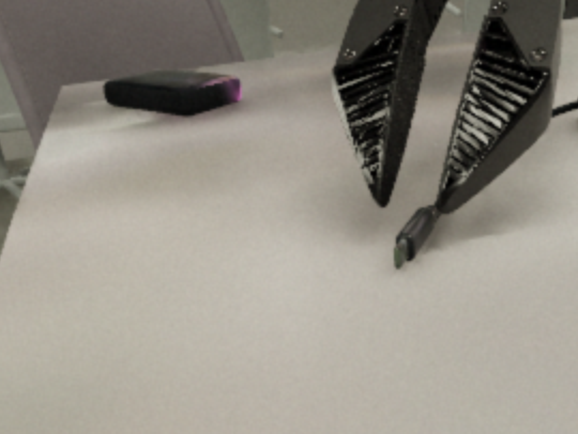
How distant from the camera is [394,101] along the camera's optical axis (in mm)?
221

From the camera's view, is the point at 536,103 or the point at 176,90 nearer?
the point at 536,103

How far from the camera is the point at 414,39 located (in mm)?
236

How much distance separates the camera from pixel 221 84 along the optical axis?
1.500 feet

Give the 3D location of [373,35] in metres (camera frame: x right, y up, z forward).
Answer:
(0.032, 0.068, 0.234)

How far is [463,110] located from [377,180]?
0.122 feet

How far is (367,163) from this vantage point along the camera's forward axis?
220 millimetres

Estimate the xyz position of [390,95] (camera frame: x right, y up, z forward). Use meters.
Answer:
(0.037, 0.044, 0.222)

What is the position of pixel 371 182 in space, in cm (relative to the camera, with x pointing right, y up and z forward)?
(2.9, 1.2, 21.8)

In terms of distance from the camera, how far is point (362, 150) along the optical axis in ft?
0.731

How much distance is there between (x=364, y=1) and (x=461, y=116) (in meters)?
0.067

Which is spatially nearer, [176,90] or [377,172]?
[377,172]

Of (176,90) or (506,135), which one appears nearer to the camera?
(506,135)

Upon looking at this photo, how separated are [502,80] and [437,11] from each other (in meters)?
0.063

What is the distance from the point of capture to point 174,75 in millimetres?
487

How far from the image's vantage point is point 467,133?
0.681 feet

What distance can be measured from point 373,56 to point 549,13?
0.199 feet

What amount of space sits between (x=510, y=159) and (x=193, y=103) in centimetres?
27.5

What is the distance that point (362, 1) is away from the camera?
9.57 inches

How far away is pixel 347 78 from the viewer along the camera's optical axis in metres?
0.233

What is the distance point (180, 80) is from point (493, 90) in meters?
0.307
